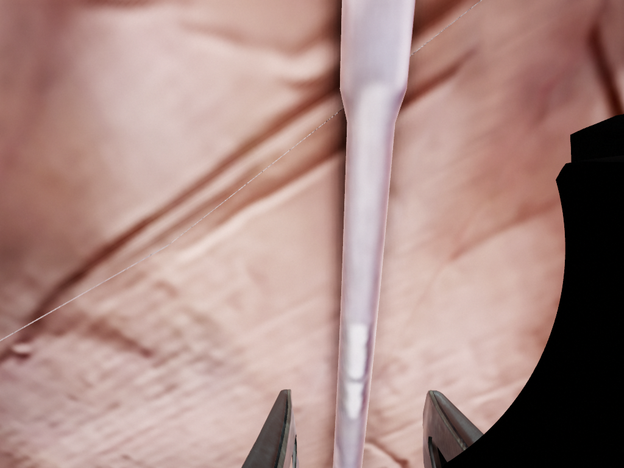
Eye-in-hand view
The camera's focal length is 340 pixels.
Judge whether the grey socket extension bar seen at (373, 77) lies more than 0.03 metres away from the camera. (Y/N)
Y.
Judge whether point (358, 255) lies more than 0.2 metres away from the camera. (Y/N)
N.
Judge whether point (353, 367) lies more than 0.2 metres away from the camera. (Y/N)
N.
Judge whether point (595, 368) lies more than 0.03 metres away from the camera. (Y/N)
N.
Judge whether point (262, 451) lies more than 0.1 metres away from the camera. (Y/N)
N.
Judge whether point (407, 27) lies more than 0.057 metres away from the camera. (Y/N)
Y.
